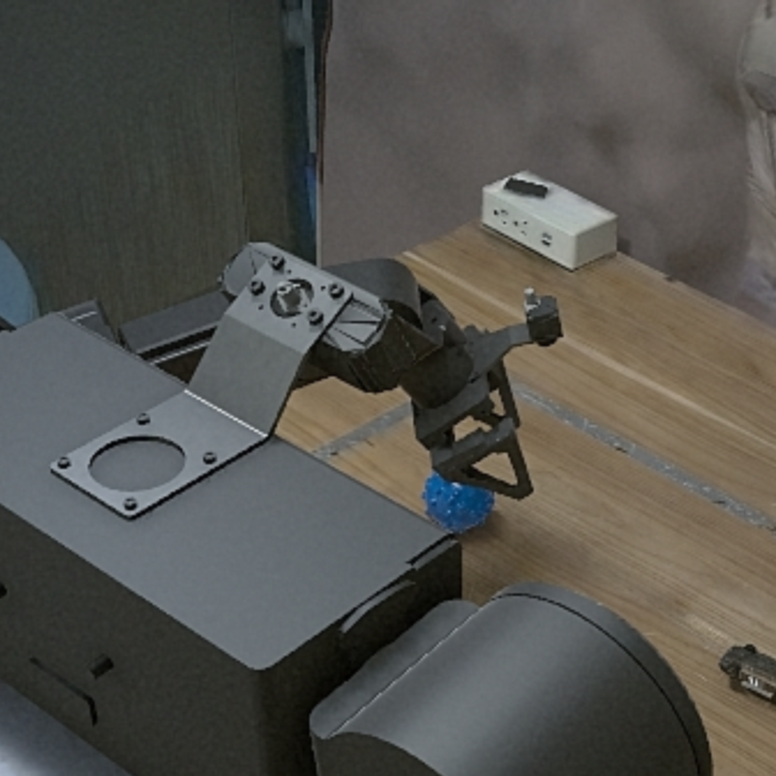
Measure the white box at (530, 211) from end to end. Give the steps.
Actual size ≈ 15.6 cm
Opposite edges: (483, 188), (609, 251)
Size in pixels = √((609 − 483)² + (251 − 188)²) = 141 px
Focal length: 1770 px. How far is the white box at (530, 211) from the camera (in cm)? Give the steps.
Depth = focal length × actual size / size in pixels = 1770 × 15.6 / 141 = 195.8 cm
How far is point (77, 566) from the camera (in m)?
0.705
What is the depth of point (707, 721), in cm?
135.0
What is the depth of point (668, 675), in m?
0.672
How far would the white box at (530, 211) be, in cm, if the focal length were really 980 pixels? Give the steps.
Depth = focal length × actual size / size in pixels = 980 × 15.6 / 141 = 108.4 cm
